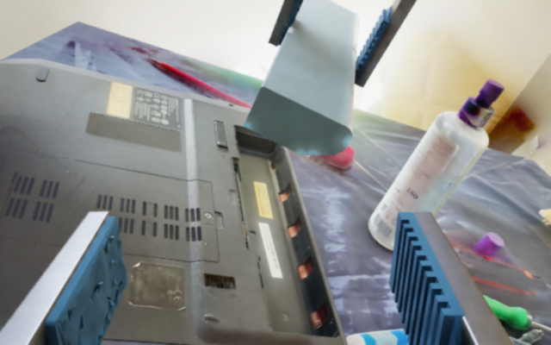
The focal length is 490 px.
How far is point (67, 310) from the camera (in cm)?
10.0
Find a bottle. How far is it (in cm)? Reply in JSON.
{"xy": [458, 145], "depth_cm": 39.5}
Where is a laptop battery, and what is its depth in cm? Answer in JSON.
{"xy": [314, 97], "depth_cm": 22.2}
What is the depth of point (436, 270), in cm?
10.9
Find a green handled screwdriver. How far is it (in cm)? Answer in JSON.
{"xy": [512, 315], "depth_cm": 43.4}
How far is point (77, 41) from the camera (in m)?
0.54
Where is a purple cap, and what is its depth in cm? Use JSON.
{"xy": [494, 244], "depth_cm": 51.1}
